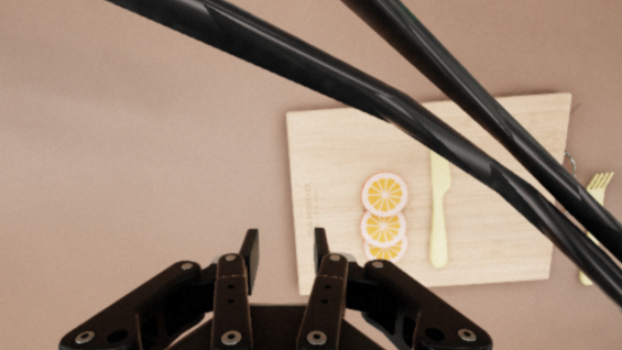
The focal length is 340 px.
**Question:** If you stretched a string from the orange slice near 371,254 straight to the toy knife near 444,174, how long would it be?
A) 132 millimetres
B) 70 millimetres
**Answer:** A

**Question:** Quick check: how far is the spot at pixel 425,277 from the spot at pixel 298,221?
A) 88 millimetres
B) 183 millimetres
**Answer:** B

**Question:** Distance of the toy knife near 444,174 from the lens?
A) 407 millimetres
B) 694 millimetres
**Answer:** A

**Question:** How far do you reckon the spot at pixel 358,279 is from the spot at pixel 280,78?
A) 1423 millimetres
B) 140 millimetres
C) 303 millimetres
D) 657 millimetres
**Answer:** C

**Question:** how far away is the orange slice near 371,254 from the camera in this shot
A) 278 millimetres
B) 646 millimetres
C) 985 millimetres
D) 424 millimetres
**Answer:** D

